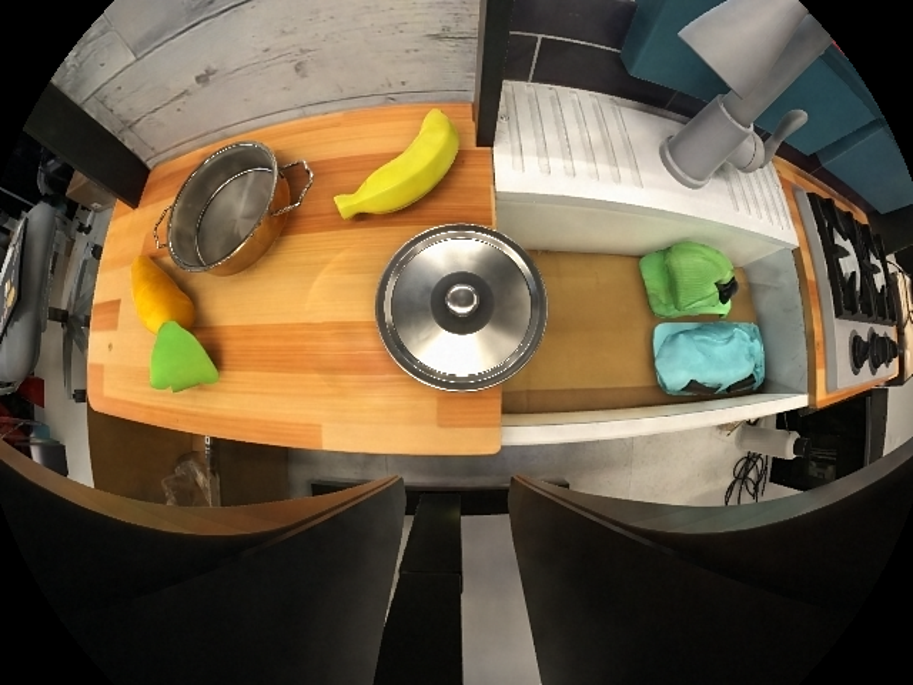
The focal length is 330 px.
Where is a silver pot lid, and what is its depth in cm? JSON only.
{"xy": [455, 327], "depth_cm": 18.4}
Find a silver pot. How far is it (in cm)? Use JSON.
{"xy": [247, 204], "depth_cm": 19.6}
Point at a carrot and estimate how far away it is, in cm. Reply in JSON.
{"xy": [157, 314], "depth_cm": 15.4}
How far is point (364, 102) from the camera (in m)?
0.200
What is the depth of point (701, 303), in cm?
23.8
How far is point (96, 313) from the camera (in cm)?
19.0
